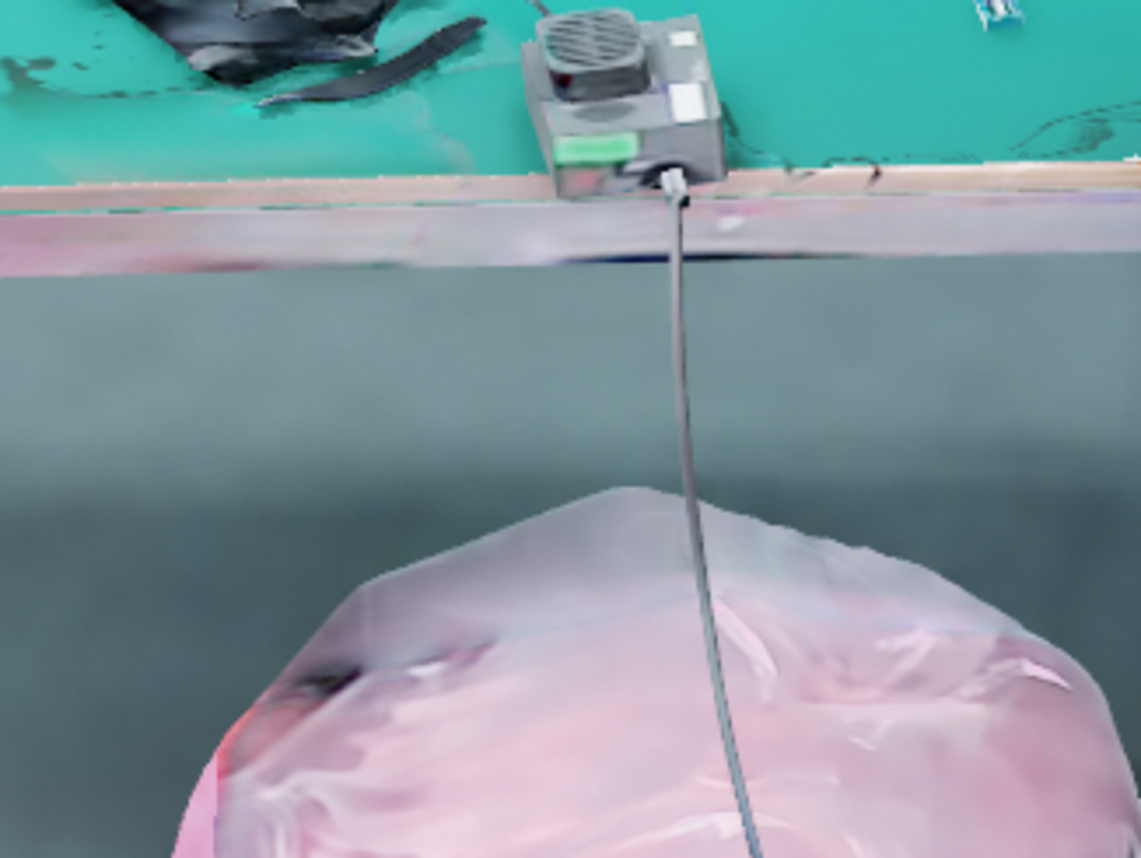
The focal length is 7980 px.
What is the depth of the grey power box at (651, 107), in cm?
323.5
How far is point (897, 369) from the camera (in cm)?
426.9
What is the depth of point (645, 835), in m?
3.475
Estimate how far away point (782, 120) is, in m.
3.231
